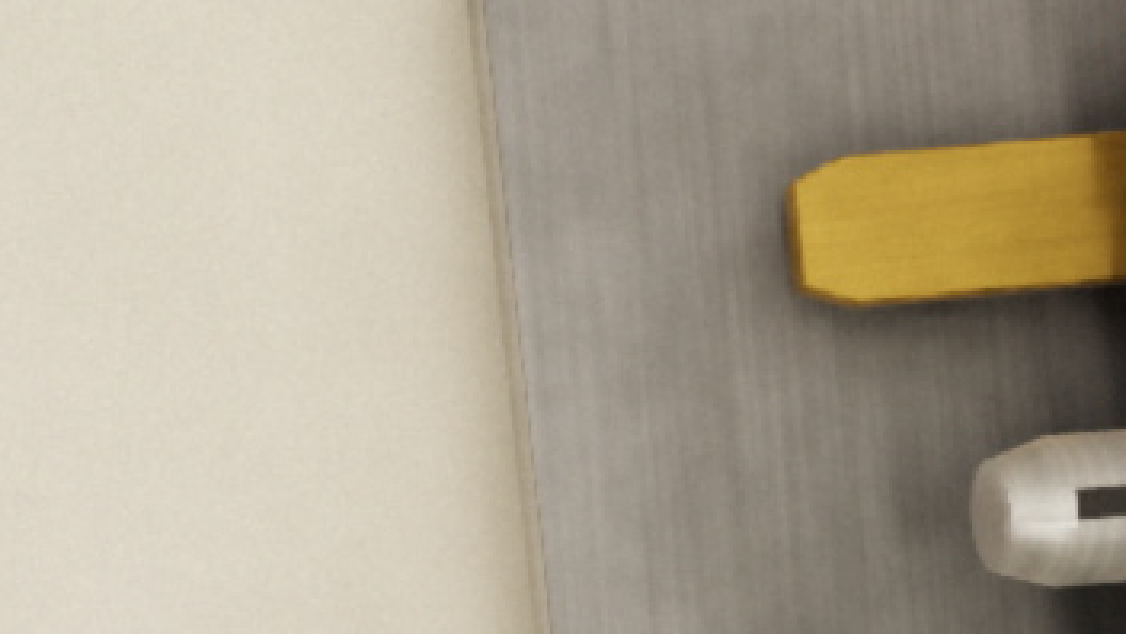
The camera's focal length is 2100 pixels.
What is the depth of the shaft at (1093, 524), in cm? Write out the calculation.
Actual size ≈ 1.2 cm
Endpoints: (1086, 433), (1098, 582)
Apparent size = √((1098 - 1086)² + (582 - 433)²) = 149 px
Distance = focal length × actual size / apparent size = 2100 × 1.2 / 149 = 16.9 cm
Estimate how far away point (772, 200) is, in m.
0.203
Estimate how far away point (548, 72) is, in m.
0.202
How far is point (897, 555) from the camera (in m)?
0.202
